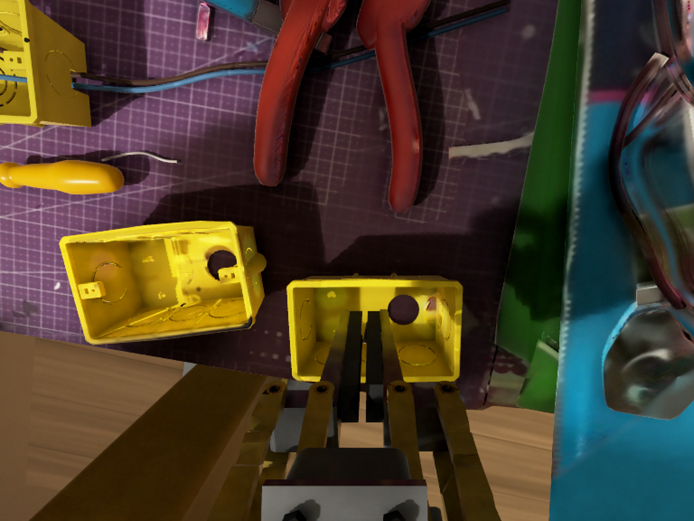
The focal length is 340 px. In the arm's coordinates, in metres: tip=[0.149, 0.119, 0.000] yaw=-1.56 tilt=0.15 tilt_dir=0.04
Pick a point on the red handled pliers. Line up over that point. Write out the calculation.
Red handled pliers: pixel (397, 21)
Spot straight below the gripper: (366, 306)
Gap right in the picture ≈ 0.018 m
Gap up in the picture ≈ 0.176 m
Picture right, in the arm's axes = (cos(yaw), sin(yaw)) = (cos(-1.56), sin(-1.56)) = (0.011, -1.000)
Picture up, in the arm's axes = (-sin(yaw), cos(yaw)) = (1.000, 0.011)
Move = gap right * picture right + gap up * picture up = 0.018 * (0.011, -1.000) + 0.176 * (1.000, 0.011) = (0.176, -0.016) m
Goal = tip + move = (0.149, 0.119) + (0.176, -0.016) = (0.325, 0.103) m
Length of the move = sqrt(0.176^2 + (-0.016)^2) = 0.177 m
Lined up already (within 0.02 m)? 0.177 >= 0.02, so no
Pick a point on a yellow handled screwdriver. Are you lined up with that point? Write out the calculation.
Yellow handled screwdriver: pixel (92, 175)
Spot straight below the gripper: (366, 306)
Gap right in the picture ≈ -0.172 m
Gap up in the picture ≈ 0.092 m
Picture right, in the arm's axes = (cos(yaw), sin(yaw)) = (cos(-1.56), sin(-1.56)) = (0.011, -1.000)
Picture up, in the arm's axes = (-sin(yaw), cos(yaw)) = (1.000, 0.011)
Move = gap right * picture right + gap up * picture up = -0.172 * (0.011, -1.000) + 0.092 * (1.000, 0.011) = (0.090, 0.173) m
Goal = tip + move = (0.149, 0.119) + (0.090, 0.173) = (0.239, 0.292) m
Length of the move = sqrt(0.090^2 + 0.173^2) = 0.195 m
Lined up (within 0.02 m)? 0.195 >= 0.02, so no
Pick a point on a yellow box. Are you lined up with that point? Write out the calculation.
Yellow box: pixel (166, 262)
Spot straight below the gripper: (366, 306)
Gap right in the picture ≈ -0.143 m
Gap up in the picture ≈ 0.033 m
Picture right, in the arm's axes = (cos(yaw), sin(yaw)) = (cos(-1.56), sin(-1.56)) = (0.011, -1.000)
Picture up, in the arm's axes = (-sin(yaw), cos(yaw)) = (1.000, 0.011)
Move = gap right * picture right + gap up * picture up = -0.143 * (0.011, -1.000) + 0.033 * (1.000, 0.011) = (0.031, 0.143) m
Goal = tip + move = (0.149, 0.119) + (0.031, 0.143) = (0.180, 0.262) m
Length of the move = sqrt(0.031^2 + 0.143^2) = 0.146 m
Lined up (within 0.02 m)? 0.146 >= 0.02, so no
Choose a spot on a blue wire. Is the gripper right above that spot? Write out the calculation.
Blue wire: pixel (239, 72)
Spot straight below the gripper: (366, 306)
Gap right in the picture ≈ -0.082 m
Gap up in the picture ≈ 0.157 m
Picture right, in the arm's axes = (cos(yaw), sin(yaw)) = (cos(-1.56), sin(-1.56)) = (0.011, -1.000)
Picture up, in the arm's axes = (-sin(yaw), cos(yaw)) = (1.000, 0.011)
Move = gap right * picture right + gap up * picture up = -0.082 * (0.011, -1.000) + 0.157 * (1.000, 0.011) = (0.156, 0.084) m
Goal = tip + move = (0.149, 0.119) + (0.156, 0.084) = (0.305, 0.203) m
Length of the move = sqrt(0.156^2 + 0.084^2) = 0.177 m
Lined up (within 0.02 m)? 0.177 >= 0.02, so no
